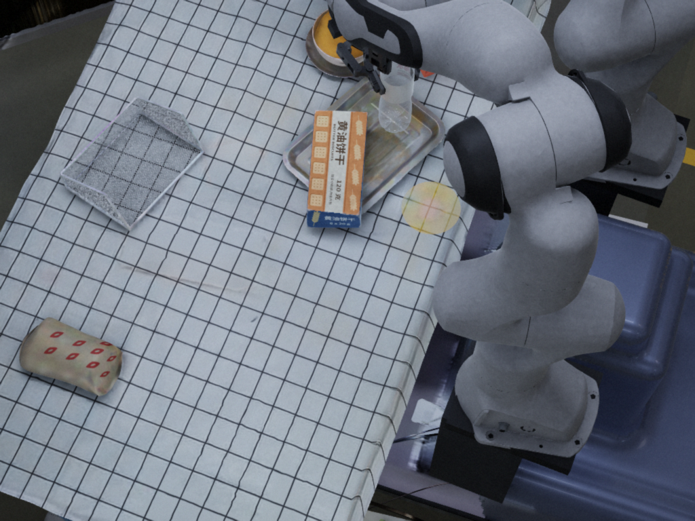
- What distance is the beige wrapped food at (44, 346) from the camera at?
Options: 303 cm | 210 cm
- 210 cm
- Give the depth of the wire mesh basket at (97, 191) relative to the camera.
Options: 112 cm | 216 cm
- 216 cm
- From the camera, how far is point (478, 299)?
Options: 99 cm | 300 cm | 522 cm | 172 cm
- 172 cm
